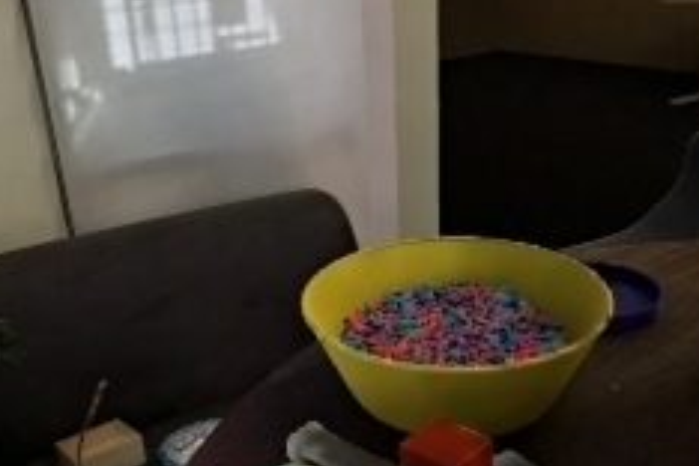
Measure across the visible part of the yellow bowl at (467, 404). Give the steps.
Physical size: about 14.3 cm
Edge pixels: (313, 329), (594, 340)
Apparent size = sqrt((594 - 313)^2 + (340 - 329)^2) = 281 px
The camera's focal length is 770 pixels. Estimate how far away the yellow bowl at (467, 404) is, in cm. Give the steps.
Depth = focal length * physical size / apparent size = 770 * 14.3 / 281 = 39.2 cm
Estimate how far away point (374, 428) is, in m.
0.447
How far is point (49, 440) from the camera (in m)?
1.619
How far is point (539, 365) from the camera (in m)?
0.377
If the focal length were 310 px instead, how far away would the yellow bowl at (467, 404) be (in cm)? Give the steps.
Depth = focal length * physical size / apparent size = 310 * 14.3 / 281 = 15.8 cm
